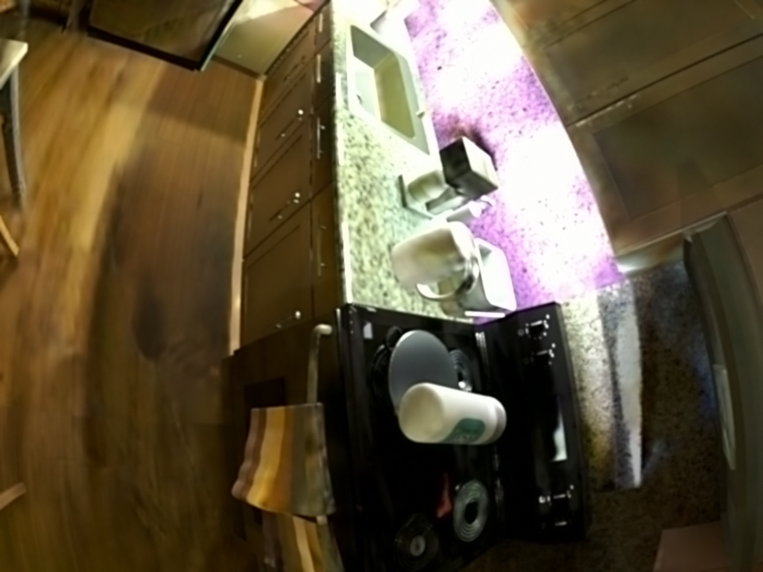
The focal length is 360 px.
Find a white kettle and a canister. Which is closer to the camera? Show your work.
White kettle: at (418, 252), depth ≈ 101.2 cm
Canister: at (481, 424), depth ≈ 75.6 cm
Comparison: 75.6 < 101.2
Closer to the camera: canister
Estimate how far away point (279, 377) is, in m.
0.961
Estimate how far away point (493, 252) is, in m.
1.228
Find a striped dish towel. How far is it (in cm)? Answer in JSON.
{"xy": [294, 485], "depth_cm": 70.0}
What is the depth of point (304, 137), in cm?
131.4
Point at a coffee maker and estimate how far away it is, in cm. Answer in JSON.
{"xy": [469, 179], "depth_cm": 107.4}
